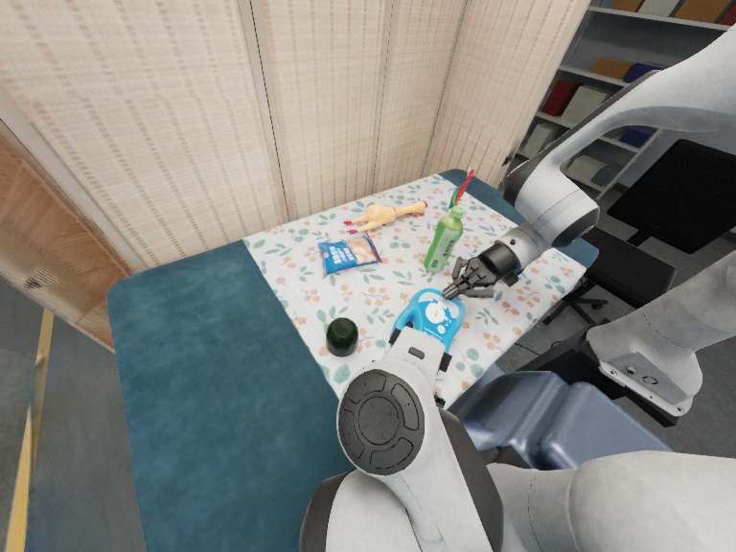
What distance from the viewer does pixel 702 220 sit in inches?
49.18

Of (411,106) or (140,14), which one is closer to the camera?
(140,14)

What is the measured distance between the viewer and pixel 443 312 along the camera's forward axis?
0.599 meters

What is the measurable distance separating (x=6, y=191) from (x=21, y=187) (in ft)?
0.121

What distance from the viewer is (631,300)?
1.222 m

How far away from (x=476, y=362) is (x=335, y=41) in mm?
984

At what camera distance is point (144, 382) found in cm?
49.9

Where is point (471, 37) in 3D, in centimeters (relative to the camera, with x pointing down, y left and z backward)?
(-102.0, -44.6, -106.5)

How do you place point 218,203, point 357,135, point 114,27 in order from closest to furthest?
point 114,27
point 218,203
point 357,135

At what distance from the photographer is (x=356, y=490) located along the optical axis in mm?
221

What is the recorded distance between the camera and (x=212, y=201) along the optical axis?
74.4 centimetres

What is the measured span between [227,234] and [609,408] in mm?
1118

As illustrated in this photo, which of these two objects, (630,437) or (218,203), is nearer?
(630,437)

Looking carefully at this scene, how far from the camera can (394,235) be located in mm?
874

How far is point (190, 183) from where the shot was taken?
26.62 inches

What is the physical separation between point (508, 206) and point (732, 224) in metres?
1.141

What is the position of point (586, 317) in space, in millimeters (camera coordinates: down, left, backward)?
(264, -1389, -1577)

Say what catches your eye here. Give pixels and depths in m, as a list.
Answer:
- dark cup (338,340): 0.531 m
- green drink bottle (442,245): 0.688 m
- rubber chicken (378,212): 0.849 m
- blue snack bag (349,255): 0.742 m
